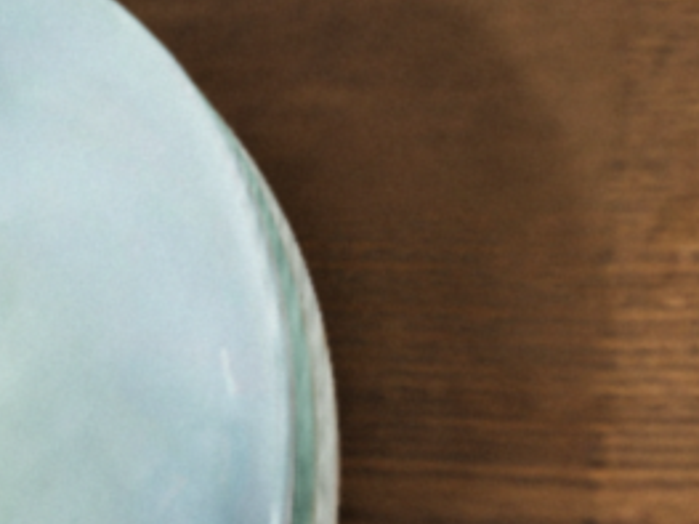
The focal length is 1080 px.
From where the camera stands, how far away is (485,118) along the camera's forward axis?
0.592ft

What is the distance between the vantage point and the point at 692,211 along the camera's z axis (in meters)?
0.16

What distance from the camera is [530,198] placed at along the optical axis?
17.2 centimetres

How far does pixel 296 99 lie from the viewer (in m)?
0.19

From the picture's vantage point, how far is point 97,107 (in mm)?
180

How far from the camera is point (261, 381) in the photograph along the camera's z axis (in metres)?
0.15

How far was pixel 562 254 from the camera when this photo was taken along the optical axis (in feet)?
0.55

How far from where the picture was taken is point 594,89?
176mm
